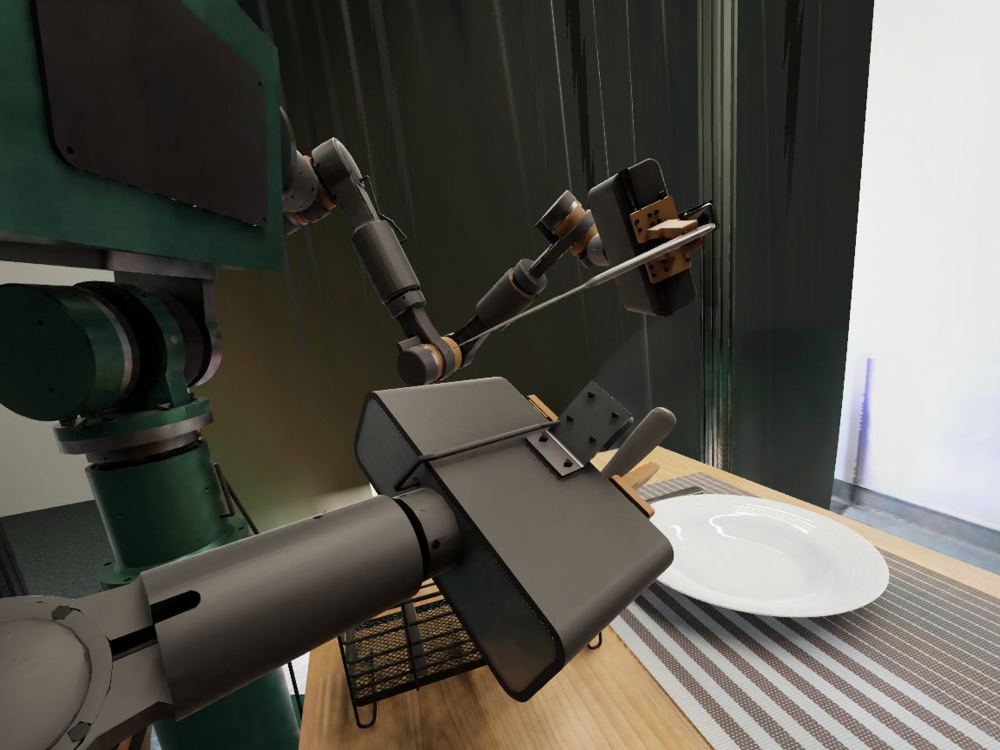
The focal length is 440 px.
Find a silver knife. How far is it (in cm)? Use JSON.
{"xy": [671, 246], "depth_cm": 34.1}
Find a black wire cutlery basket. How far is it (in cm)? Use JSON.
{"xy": [405, 687], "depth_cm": 30.7}
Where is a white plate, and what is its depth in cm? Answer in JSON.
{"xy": [782, 571], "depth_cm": 41.1}
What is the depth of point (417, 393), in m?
0.218
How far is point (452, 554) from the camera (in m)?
0.174
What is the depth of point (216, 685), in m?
0.117
